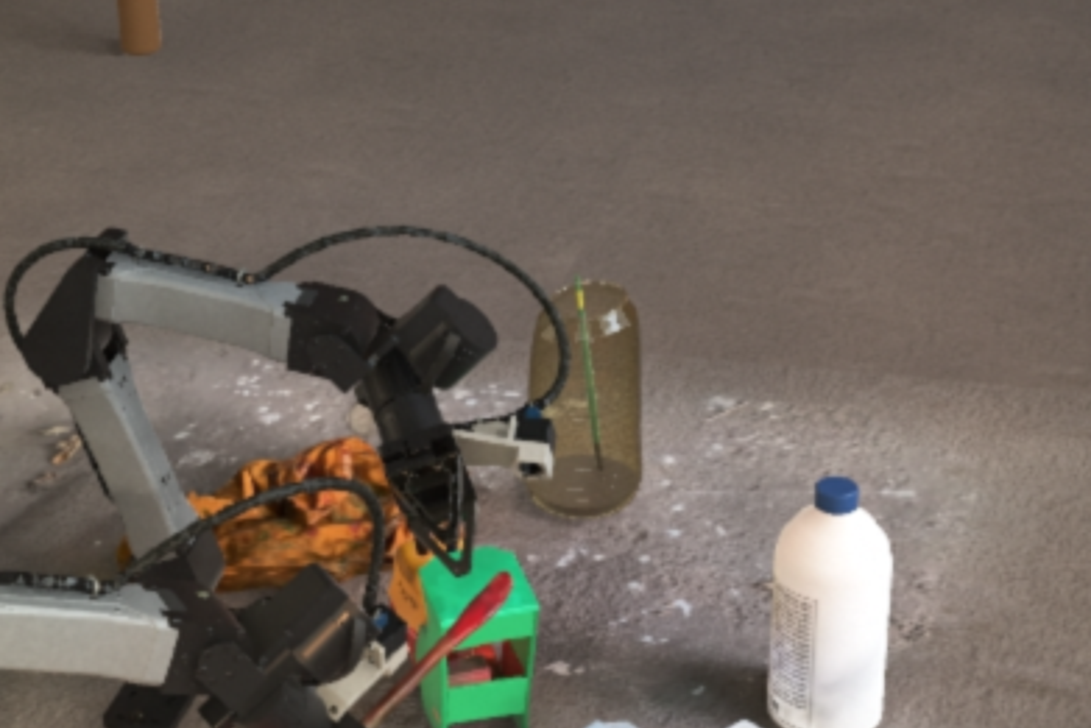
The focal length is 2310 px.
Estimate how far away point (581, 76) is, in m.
3.739
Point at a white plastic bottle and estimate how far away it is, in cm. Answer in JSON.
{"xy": [830, 662], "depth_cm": 203.2}
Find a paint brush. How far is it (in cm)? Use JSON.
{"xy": [495, 592], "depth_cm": 188.5}
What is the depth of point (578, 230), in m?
3.168
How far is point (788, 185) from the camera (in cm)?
326.1
